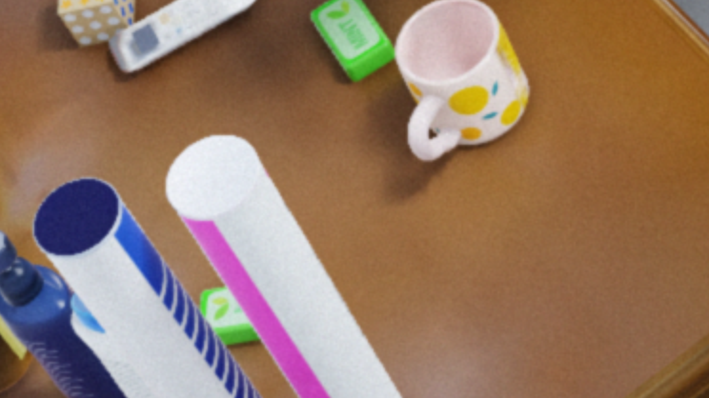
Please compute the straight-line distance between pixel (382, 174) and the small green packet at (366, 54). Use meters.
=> 0.12 m.
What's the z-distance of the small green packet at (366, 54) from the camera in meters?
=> 2.61 m.
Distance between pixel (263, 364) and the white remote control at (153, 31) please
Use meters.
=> 0.39 m.
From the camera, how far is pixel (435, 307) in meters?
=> 2.46 m.
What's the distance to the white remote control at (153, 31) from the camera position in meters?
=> 2.72 m.
